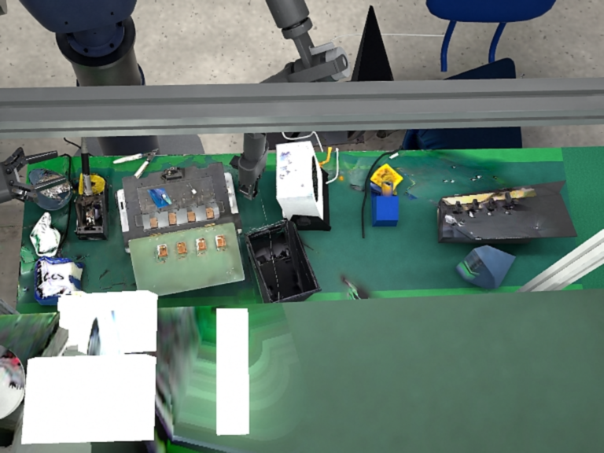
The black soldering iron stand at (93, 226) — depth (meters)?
1.97 m
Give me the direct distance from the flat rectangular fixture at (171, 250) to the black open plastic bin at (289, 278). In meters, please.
0.32 m
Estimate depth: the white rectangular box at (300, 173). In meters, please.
1.81 m
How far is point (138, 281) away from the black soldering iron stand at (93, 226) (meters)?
0.26 m
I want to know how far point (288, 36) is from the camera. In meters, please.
1.81 m
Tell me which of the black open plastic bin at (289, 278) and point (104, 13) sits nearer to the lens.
point (104, 13)
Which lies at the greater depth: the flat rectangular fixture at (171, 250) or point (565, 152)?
point (565, 152)
